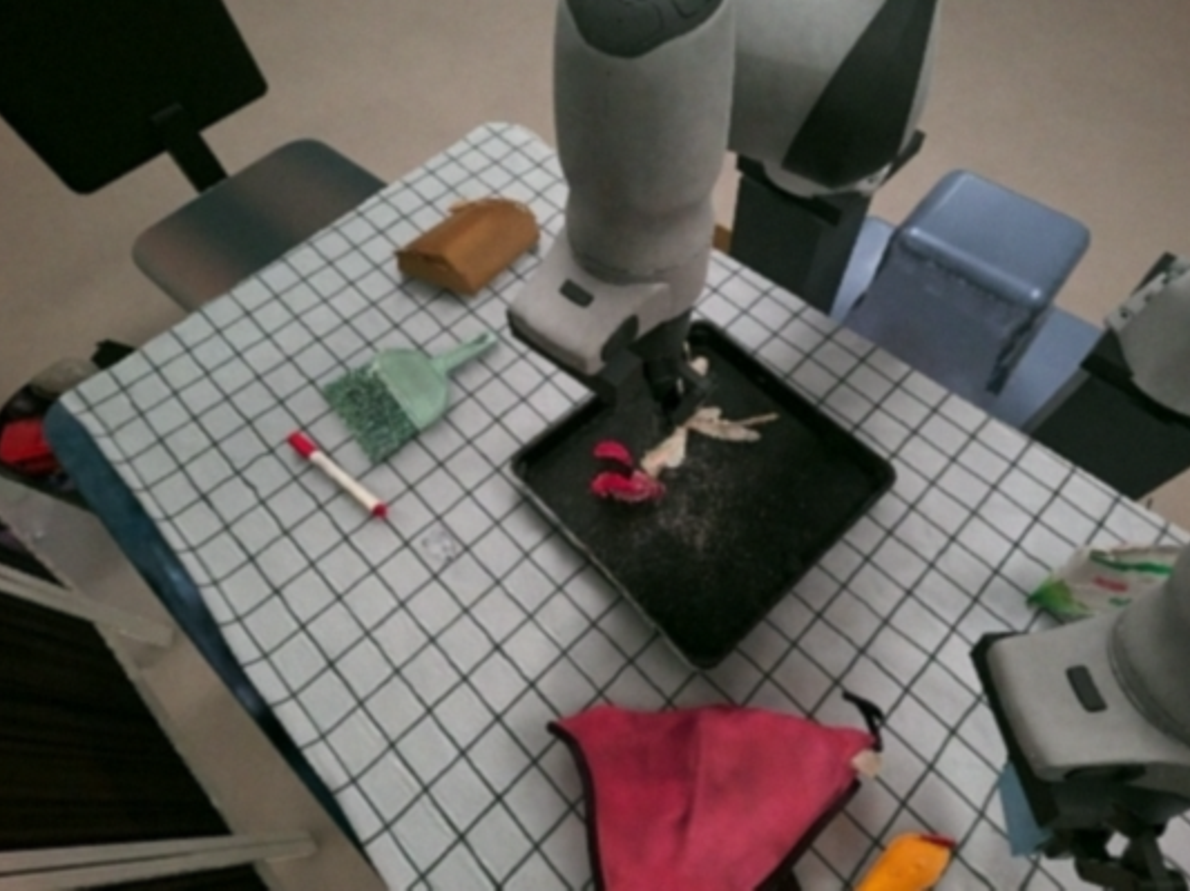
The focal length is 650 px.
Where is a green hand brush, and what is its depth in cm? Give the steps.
Location: (427, 382)
Opposite edges: (348, 425), (493, 331)
Span in pixels = √((493 - 348)² + (425 - 331)²) = 173 px
Physical span ≈ 19.0 cm
Distance = focal length × physical span / span in pixels = 650 × 19.0 / 173 = 71.4 cm
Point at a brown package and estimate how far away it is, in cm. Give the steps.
Location: (461, 255)
Opposite edges: (446, 217), (495, 278)
Span in pixels = √((495 - 446)² + (278 - 217)²) = 78 px
Physical span ≈ 9.7 cm
Distance = focal length × physical span / span in pixels = 650 × 9.7 / 78 = 80.8 cm
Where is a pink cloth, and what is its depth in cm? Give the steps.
Location: (715, 802)
Opposite edges: (584, 805), (859, 788)
Span in pixels = √((859 - 584)² + (805 - 788)²) = 276 px
Physical span ≈ 19.8 cm
Distance = focal length × physical span / span in pixels = 650 × 19.8 / 276 = 46.6 cm
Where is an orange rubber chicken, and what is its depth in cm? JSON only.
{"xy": [920, 856], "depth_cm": 48.0}
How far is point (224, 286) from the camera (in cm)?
112.6
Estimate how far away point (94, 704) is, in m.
0.921
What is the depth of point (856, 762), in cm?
46.3
